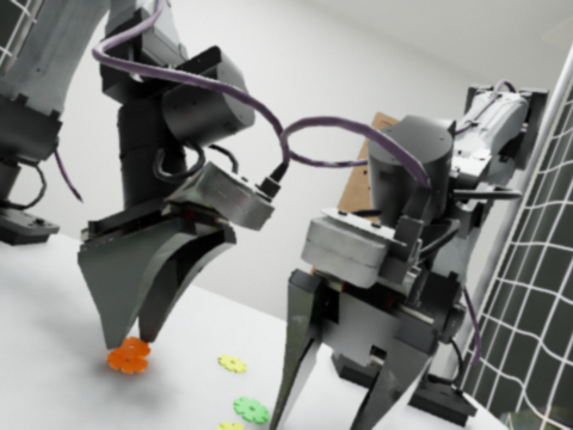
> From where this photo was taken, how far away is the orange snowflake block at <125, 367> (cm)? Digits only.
26.6
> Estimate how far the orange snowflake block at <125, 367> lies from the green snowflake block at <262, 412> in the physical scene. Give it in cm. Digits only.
11.6
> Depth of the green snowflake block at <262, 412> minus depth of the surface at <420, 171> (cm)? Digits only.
11.3
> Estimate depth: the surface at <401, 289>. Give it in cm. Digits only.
20.4
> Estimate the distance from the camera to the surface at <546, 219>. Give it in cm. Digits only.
64.5
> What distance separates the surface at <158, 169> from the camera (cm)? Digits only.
26.1
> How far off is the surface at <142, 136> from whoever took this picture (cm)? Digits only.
29.2
